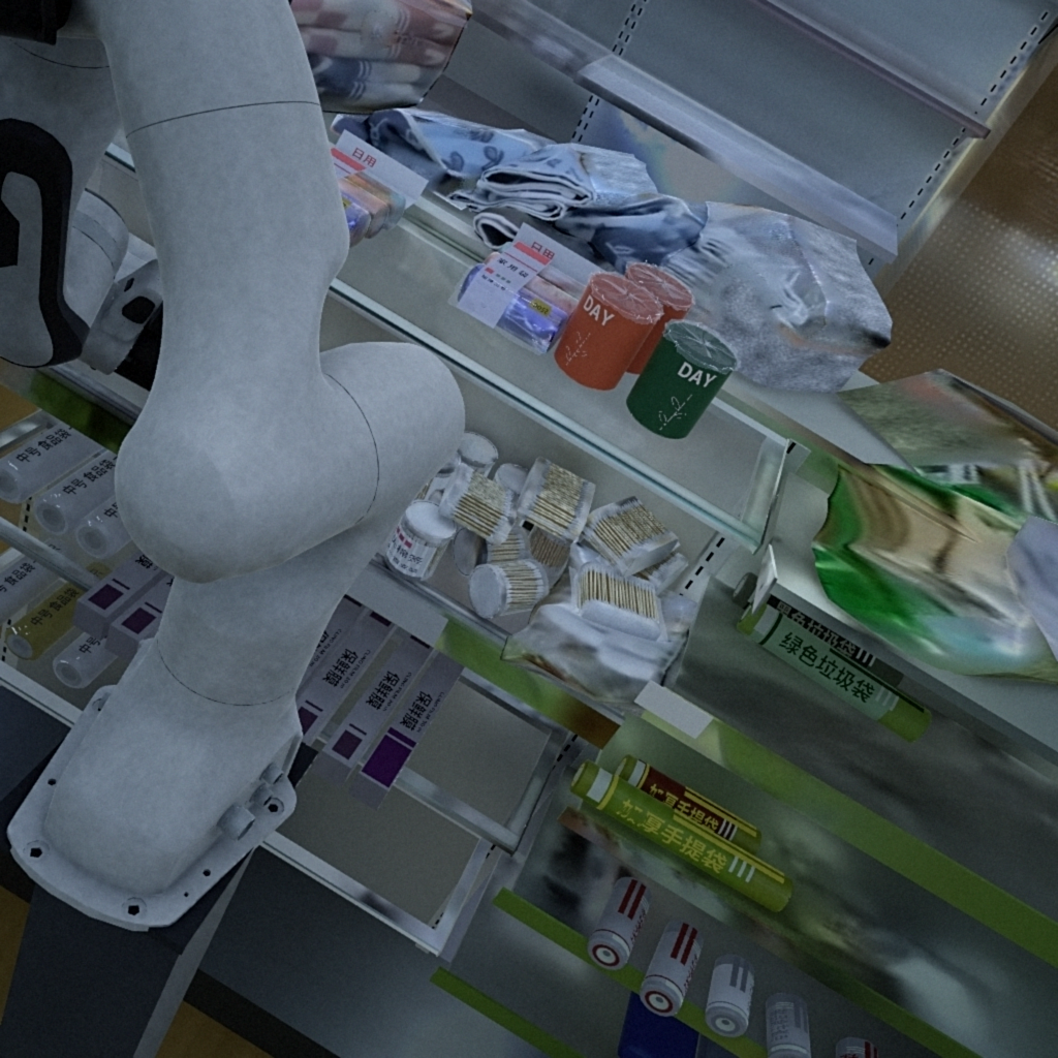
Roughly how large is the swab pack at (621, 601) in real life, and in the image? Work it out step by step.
Actual size ≈ 11.7 cm
Edge pixels: (570, 583), (663, 617)
Size in pixels = √((663 − 570)² + (617 − 583)²) = 99 px
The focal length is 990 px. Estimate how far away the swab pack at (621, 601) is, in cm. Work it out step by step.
Depth = focal length × actual size / size in pixels = 990 × 11.7 / 99 = 117.0 cm
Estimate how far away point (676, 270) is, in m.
1.13
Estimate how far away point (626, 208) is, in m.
1.13
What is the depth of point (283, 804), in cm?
80.6
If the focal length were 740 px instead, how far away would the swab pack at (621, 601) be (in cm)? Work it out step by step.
Depth = focal length × actual size / size in pixels = 740 × 11.7 / 99 = 87.5 cm
